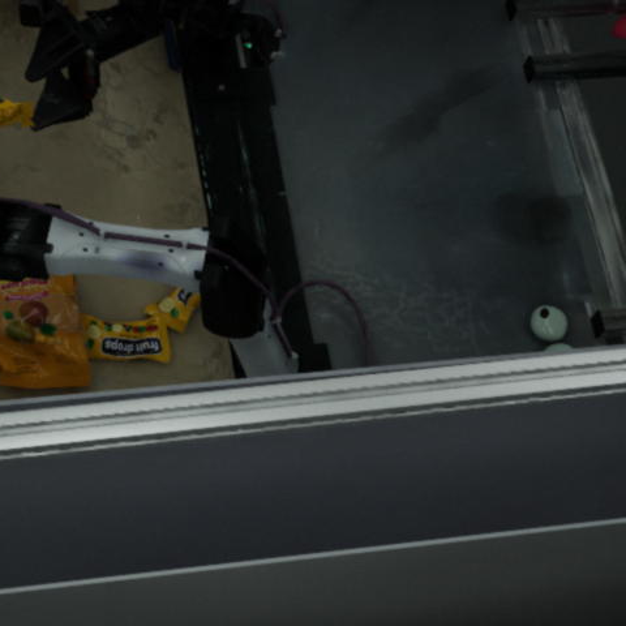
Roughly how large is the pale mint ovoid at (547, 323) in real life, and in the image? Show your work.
True span: about 5.0 cm
Edge pixels: (531, 323), (567, 323)
Span in pixels = 567 - 531 = 36 px
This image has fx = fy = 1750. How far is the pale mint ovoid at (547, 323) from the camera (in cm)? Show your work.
Depth = focal length * true span / span in pixels = 1750 * 5.0 / 36 = 243.1 cm
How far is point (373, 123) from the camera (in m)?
2.550
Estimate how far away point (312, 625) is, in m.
1.492
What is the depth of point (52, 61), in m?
2.076
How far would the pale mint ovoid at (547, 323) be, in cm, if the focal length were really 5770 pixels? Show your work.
Depth = focal length * true span / span in pixels = 5770 * 5.0 / 36 = 801.4 cm
